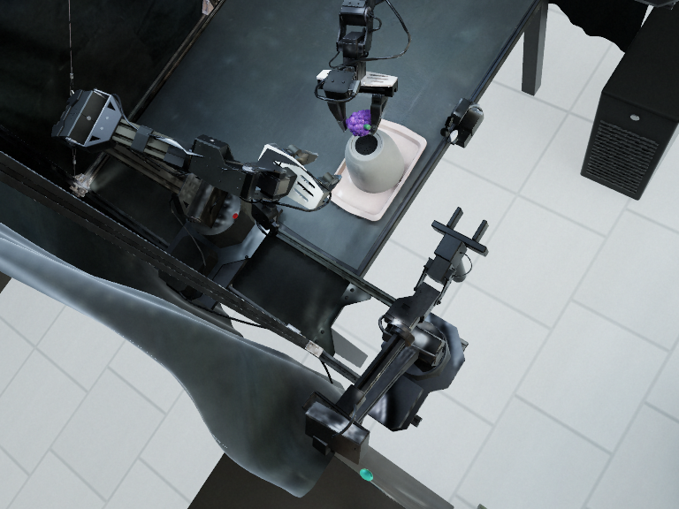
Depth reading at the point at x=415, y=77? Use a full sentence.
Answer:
Judging by eye, the point at x=415, y=77 is 1.42 m from the camera.
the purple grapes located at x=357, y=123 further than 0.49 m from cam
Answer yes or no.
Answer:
yes
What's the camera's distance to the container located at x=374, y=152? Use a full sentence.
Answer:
From the lens, the container located at x=374, y=152 is about 1.26 m away.
